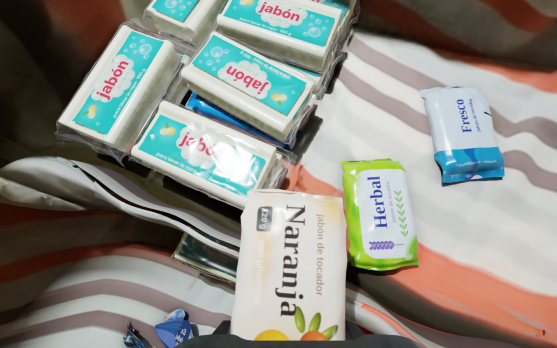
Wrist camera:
Operator: How much should the claw move across and up or down to aim at the green soap bar near (377, 241)? (in centimeters) No need to be exact. Answer in JSON. Use signs: + is right and up.
Robot: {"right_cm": 8, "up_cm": 0}
Operator: the wrapped soap bar near (464, 120) relative to the jaws, all three axes please
(in centimeters) No need to be exact. Answer in JSON. Count right and up and forward as positive.
Robot: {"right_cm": 18, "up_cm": 11, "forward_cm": 14}
Operator: How far does the hand need to go straight ahead to be even with the green soap bar near (377, 241)? (in centimeters) No need to be exact. Answer in JSON.
Robot: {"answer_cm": 9}
